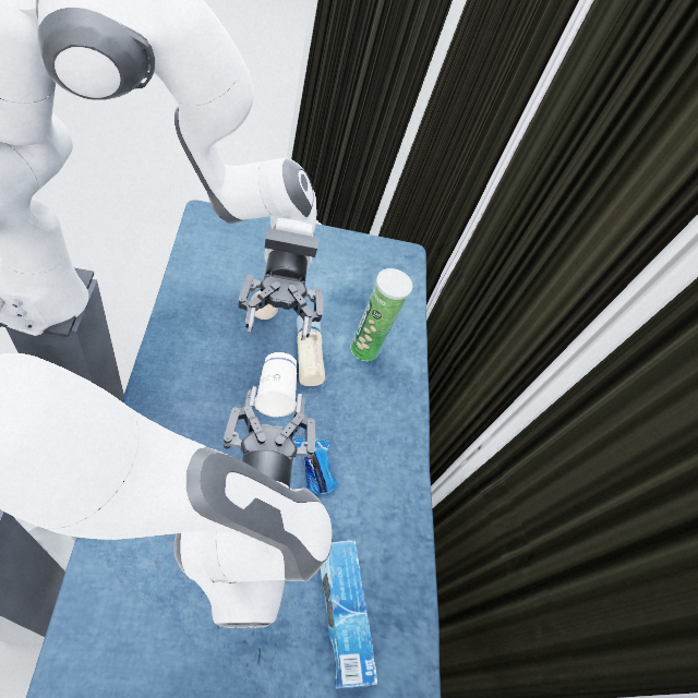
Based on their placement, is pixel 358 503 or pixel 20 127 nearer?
pixel 20 127

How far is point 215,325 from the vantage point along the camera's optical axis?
117.3 centimetres

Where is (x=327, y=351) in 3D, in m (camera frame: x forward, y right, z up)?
(1.202, -0.047, -0.006)

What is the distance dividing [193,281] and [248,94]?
55.1cm

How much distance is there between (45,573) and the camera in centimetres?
114.3

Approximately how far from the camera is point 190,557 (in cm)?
60.0

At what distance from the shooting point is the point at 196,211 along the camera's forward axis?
4.413 feet

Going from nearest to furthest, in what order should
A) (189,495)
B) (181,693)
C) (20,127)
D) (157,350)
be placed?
(189,495) < (20,127) < (181,693) < (157,350)

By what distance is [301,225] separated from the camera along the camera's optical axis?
94.0 cm

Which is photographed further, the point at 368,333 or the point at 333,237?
the point at 333,237

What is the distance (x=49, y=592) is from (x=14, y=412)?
42.86 inches

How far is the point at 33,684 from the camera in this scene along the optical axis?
2.532ft

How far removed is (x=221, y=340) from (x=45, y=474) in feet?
2.65

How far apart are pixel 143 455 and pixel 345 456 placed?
2.222 ft

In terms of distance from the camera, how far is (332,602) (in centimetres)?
87.5

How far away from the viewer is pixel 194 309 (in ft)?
3.88

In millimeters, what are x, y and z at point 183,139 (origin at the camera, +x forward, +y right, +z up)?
(826, -253, 321)
